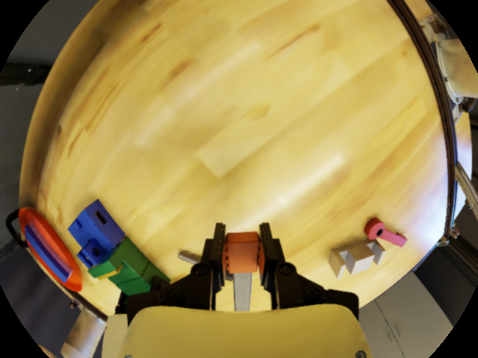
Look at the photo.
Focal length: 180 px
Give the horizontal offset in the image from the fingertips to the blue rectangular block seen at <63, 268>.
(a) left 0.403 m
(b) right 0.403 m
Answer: a
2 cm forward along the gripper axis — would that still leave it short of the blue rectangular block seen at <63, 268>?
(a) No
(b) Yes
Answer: b
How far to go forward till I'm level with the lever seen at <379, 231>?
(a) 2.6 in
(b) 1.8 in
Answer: b
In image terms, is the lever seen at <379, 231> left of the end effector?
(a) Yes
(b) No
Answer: b
